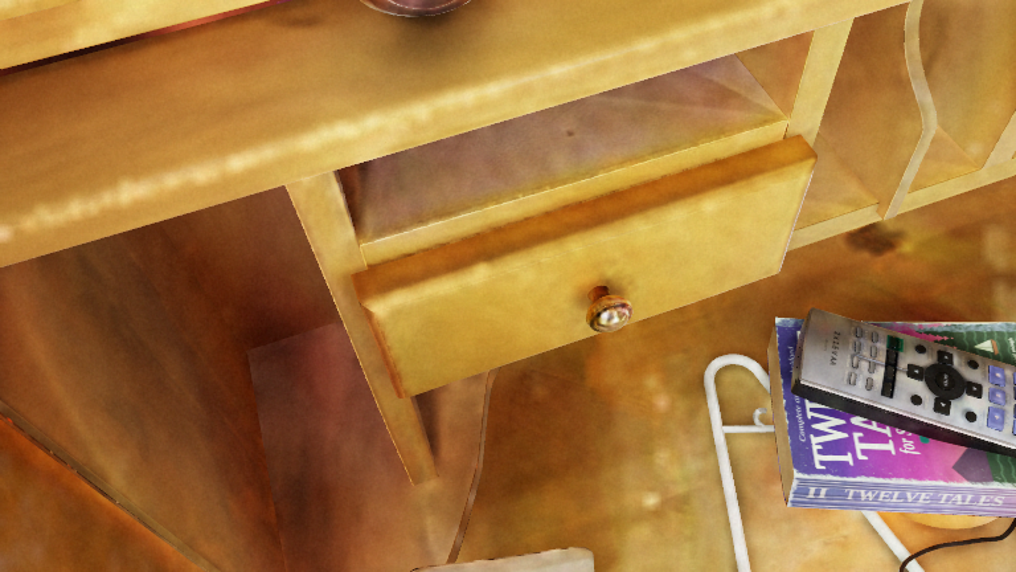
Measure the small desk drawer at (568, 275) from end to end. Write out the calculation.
Actual size ≈ 20.2 cm
Edges: (374, 337), (802, 203)
Size in pixels = √((802 - 374)² + (337 - 203)²) = 448 px
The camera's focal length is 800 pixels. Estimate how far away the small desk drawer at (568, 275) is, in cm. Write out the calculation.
Depth = focal length × actual size / size in pixels = 800 × 20.2 / 448 = 36.1 cm
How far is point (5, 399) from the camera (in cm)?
23.1
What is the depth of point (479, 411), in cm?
53.2
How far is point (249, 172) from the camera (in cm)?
19.6
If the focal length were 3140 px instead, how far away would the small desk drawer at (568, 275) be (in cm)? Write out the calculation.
Depth = focal length × actual size / size in pixels = 3140 × 20.2 / 448 = 141.6 cm
